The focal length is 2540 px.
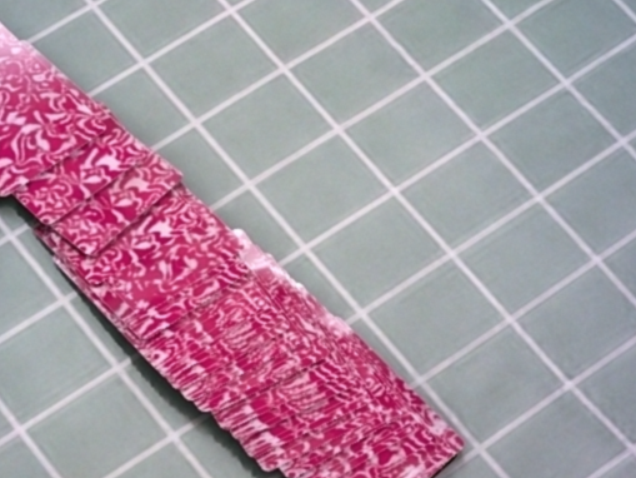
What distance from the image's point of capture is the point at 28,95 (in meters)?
1.088

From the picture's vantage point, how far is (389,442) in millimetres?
1008

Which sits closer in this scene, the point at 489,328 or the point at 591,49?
the point at 489,328

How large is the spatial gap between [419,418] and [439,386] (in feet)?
0.069

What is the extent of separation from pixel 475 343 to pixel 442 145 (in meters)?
0.097

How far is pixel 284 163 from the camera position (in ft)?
3.553

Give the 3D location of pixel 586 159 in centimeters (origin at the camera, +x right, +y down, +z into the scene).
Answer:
(11.5, -3.4, 109.2)

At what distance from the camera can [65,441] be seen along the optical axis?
101.1 cm

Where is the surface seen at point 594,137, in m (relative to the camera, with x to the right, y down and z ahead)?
(0.119, -0.044, 1.098)

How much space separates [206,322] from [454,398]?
10.5 cm

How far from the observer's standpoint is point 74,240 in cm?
104.9

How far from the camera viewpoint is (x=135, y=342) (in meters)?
1.024

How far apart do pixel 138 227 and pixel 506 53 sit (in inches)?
7.34

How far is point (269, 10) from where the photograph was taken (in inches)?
44.28

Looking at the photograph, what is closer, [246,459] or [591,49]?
[246,459]

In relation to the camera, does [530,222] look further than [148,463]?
Yes

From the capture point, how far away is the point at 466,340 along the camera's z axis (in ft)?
3.422
